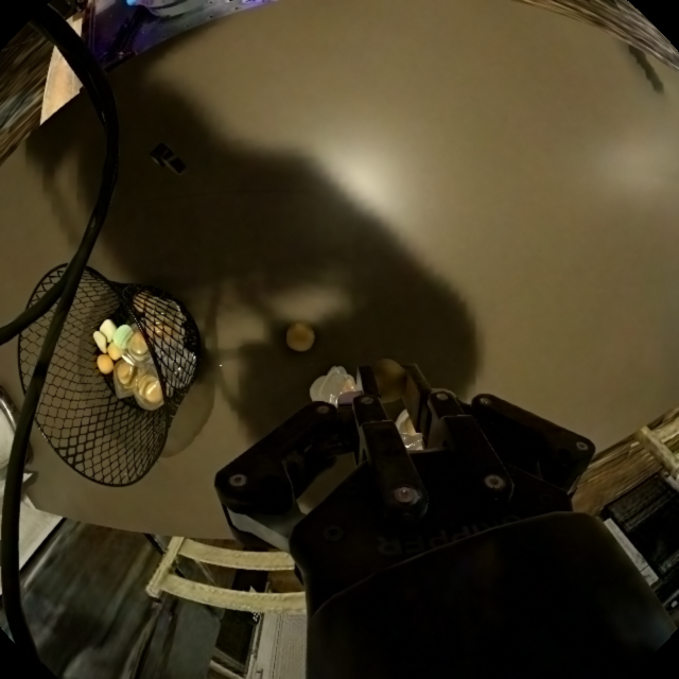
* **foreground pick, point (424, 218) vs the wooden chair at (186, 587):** point (424, 218)
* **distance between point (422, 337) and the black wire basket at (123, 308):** 302 millimetres
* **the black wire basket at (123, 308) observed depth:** 262 millimetres
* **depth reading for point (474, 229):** 249 millimetres
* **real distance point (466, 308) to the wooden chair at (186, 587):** 698 millimetres
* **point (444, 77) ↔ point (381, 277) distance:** 214 millimetres
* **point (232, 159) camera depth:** 231 millimetres
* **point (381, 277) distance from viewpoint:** 261 millimetres
